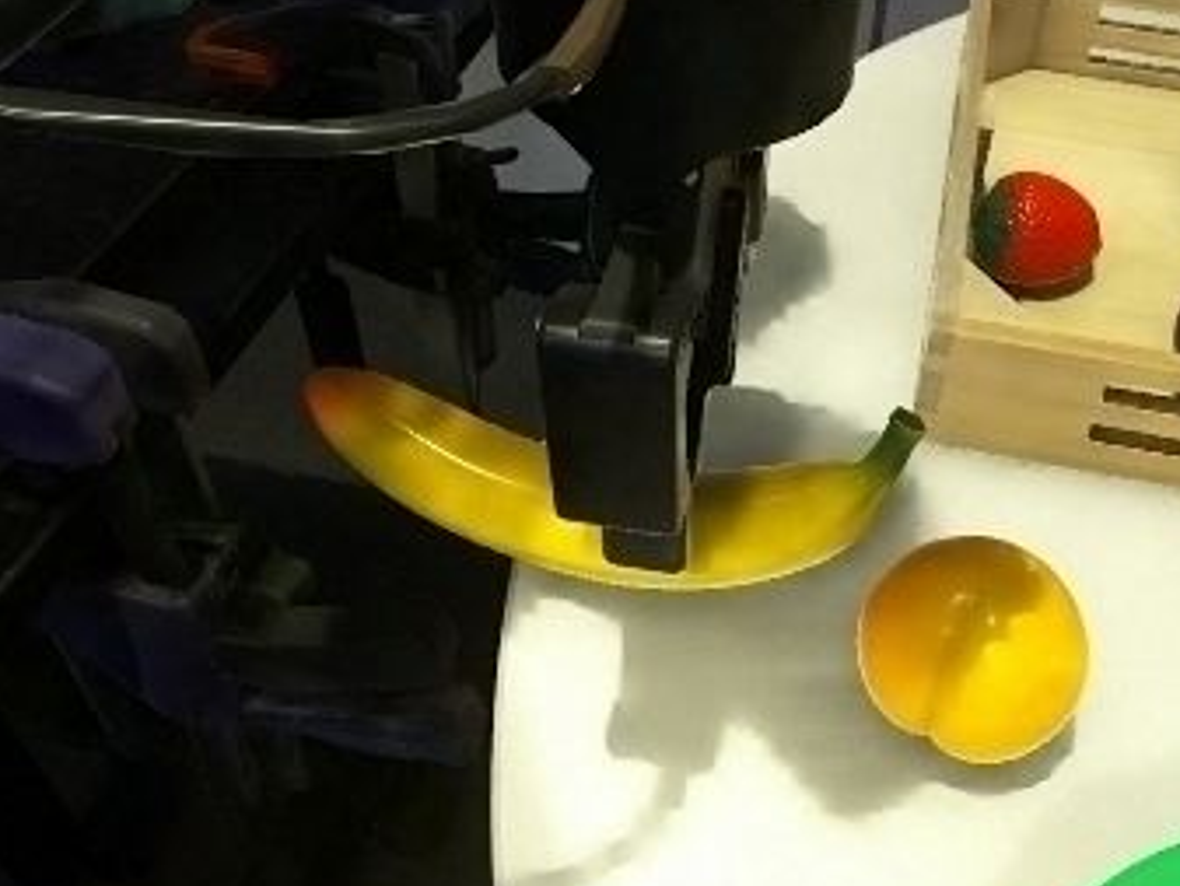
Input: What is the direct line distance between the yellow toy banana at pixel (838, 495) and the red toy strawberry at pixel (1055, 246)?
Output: 0.180 m
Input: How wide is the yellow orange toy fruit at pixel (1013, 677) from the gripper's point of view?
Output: 0.061 m
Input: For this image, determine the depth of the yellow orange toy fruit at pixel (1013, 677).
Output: 0.301 m
